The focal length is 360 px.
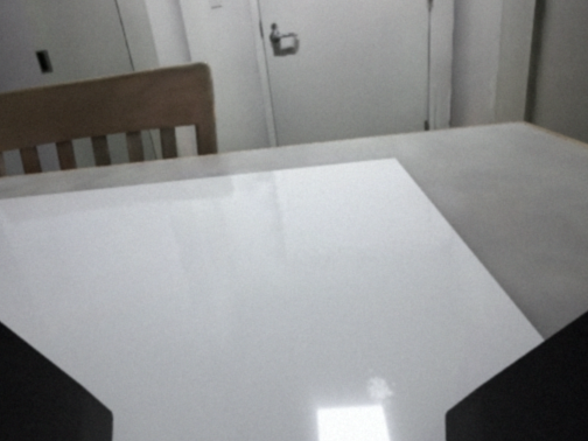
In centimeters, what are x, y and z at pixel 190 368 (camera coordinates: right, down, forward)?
(-4.7, 6.5, 16.6)

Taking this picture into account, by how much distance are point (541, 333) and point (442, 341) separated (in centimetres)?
4.6

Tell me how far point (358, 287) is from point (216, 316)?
0.078 metres

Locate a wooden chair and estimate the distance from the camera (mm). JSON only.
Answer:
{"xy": [156, 91], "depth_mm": 555}

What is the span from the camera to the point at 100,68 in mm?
1571

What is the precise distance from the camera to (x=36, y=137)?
56.4cm

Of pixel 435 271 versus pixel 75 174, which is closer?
pixel 435 271

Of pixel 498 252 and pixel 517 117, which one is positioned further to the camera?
pixel 517 117

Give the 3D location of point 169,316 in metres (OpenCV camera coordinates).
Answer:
(-0.069, 0.051, 0.197)

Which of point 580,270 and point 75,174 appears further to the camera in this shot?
point 75,174

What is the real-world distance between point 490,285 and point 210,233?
0.185 m

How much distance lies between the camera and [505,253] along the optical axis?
0.744ft

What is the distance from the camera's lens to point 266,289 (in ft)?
0.685

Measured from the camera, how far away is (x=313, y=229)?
0.265 m

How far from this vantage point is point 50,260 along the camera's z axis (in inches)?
10.40

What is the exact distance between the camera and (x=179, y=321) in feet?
0.632

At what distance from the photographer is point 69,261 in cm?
26.0

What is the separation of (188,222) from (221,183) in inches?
3.38
